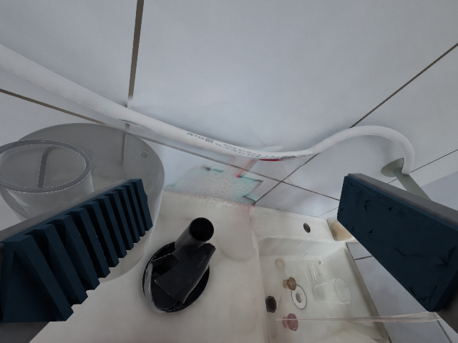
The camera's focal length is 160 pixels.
(1) In this image, is the white hose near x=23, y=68 less than 17 inches from the tips of the fingers?
Solution: Yes.
(2) Should the end effector go left or right so it's aligned with pixel x=172, y=258?
Solution: I'd say left.
(3) Tell me the gap between the fingertips and pixel x=212, y=233. Use inches.
Solution: Close to 6.6 inches.
